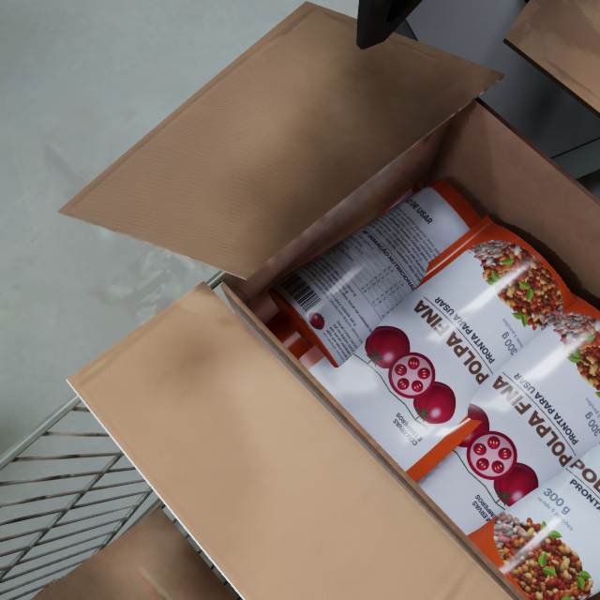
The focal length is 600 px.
Query: what depth is the wire shopping cart at (61, 412) at
Result: 482 mm
Query: what depth is pixel (537, 103) at
Result: 1121 mm
Query: what depth is pixel (542, 185) at
Result: 377 mm
Query: what depth is pixel (262, 307) at
Result: 455 mm
Query: what depth is pixel (559, 228) at
Result: 396 mm
Query: what depth is pixel (130, 173) at
Result: 341 mm
Query: Distance of pixel (124, 200) from the lens?
Result: 337 mm
